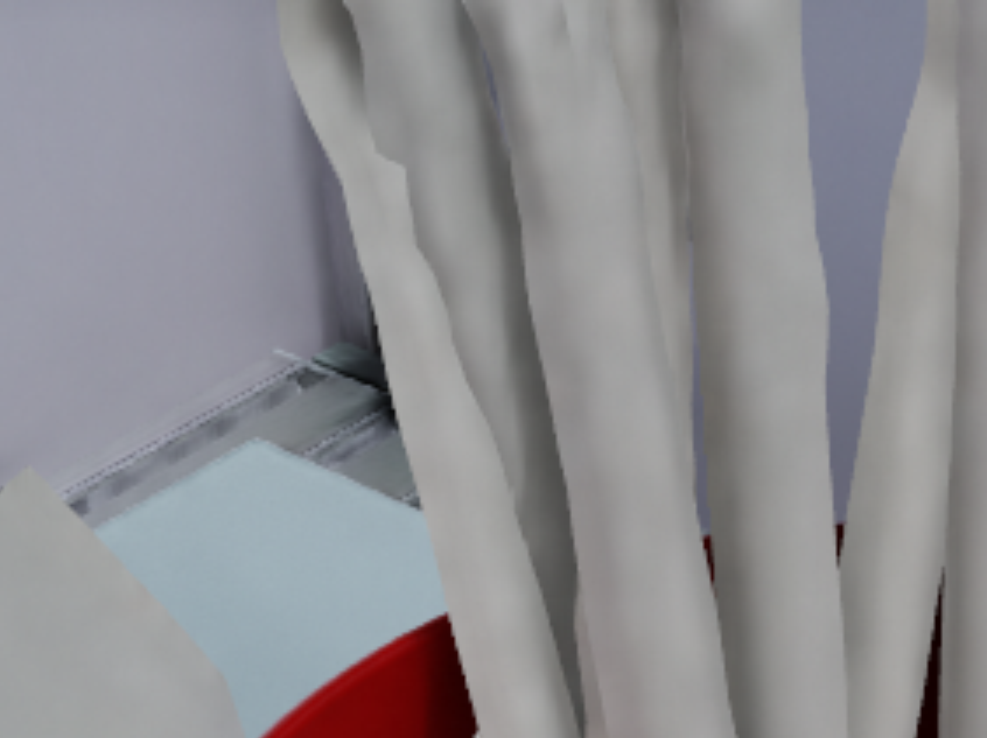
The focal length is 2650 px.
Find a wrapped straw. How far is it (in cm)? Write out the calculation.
Pixel: (677, 655)
Edge pixels: (602, 709), (727, 685)
Apparent size = sqrt((727 - 602)**2 + (709 - 685)**2) = 127 px
Actual size ~ 1.0 cm
Depth = focal length * actual size / apparent size = 2650 * 1.0 / 127 = 20.9 cm
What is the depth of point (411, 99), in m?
0.203
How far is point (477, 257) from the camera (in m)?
0.206
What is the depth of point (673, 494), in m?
0.205
